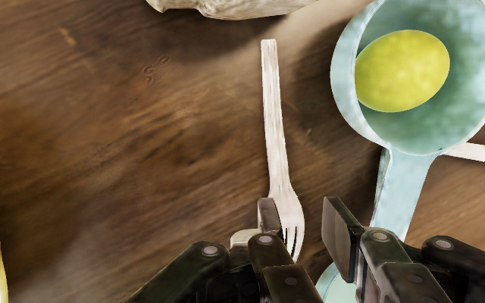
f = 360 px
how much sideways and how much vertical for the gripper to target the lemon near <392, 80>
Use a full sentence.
The planar move that aligns the end effector with the lemon near <392, 80> is 58 mm to the right and 59 mm up.

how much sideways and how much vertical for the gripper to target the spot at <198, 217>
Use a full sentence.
The planar move that aligns the end effector with the spot at <198, 217> is 51 mm to the left and 29 mm down.

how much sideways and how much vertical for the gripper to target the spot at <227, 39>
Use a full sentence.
The planar move that aligns the end effector with the spot at <227, 39> is 31 mm to the left and 82 mm up.

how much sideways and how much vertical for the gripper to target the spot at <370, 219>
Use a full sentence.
The planar move that aligns the end effector with the spot at <370, 219> is 70 mm to the right and 42 mm down.

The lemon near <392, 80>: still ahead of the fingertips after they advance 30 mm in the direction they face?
Yes.

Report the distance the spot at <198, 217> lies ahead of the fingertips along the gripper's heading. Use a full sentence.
The along-axis distance from the fingertips to the spot at <198, 217> works out to 62 mm.

